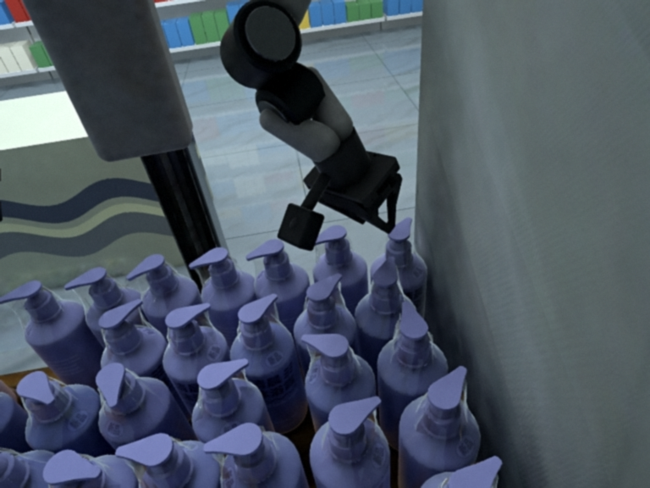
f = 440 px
distance from camera to point (x=69, y=214)? Give it in centimetres. No need to be exact.

Point (x=69, y=214) sits about 164 cm away.

Is distance camera to the purple pump bottle at (x=355, y=435) smaller than 20 cm? (Y/N)

N

What's the length of the vector from the purple pump bottle at (x=355, y=435) to point (x=51, y=387)? Give it in centimetres. No need to be exact.

The distance is about 34 cm.

